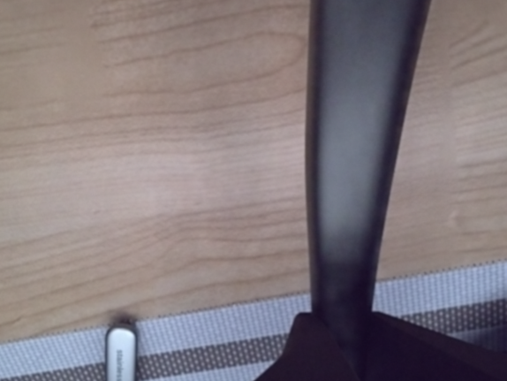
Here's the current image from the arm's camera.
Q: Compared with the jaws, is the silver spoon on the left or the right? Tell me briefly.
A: The silver spoon? left.
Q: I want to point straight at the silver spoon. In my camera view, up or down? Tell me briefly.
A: Needs to go down.
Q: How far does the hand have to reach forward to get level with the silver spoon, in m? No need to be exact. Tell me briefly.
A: 0.06 m in the pointing direction.
